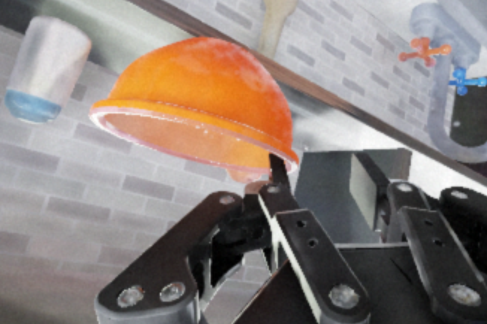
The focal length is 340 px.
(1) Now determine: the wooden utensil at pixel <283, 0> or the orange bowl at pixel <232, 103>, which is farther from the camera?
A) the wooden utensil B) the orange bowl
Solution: A) the wooden utensil
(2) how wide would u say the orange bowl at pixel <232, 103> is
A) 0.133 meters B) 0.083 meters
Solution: B) 0.083 meters
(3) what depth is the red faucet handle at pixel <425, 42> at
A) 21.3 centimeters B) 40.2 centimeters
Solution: B) 40.2 centimeters
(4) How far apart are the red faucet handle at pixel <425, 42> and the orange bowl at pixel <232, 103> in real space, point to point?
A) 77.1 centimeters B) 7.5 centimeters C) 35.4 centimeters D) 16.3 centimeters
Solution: C) 35.4 centimeters
